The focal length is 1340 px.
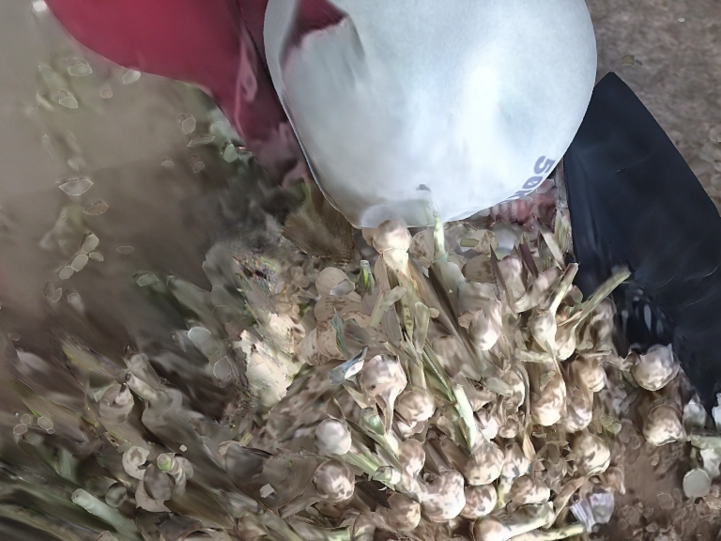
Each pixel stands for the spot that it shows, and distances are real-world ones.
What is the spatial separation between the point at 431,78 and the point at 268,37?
12.13 inches

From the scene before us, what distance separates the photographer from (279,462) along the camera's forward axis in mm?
1476

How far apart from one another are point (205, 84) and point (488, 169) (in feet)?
1.384

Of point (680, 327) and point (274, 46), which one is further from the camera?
point (274, 46)

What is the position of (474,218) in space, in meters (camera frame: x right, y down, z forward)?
(0.142, -0.065, 1.659)

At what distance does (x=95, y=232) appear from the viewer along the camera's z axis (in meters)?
1.702

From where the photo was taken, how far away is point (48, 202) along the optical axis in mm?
1711

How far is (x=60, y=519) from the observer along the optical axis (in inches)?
60.06

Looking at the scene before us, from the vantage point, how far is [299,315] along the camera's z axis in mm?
1639

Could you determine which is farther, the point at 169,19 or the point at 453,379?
the point at 169,19

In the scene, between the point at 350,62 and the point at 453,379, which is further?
the point at 350,62

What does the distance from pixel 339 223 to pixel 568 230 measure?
28.7cm

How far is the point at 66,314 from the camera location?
165.0cm

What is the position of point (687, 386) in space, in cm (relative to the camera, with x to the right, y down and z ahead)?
(39.5, 14.0, 161.1)

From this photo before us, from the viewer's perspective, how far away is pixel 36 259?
1.690 m

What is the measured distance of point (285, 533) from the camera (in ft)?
4.650

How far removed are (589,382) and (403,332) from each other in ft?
0.811
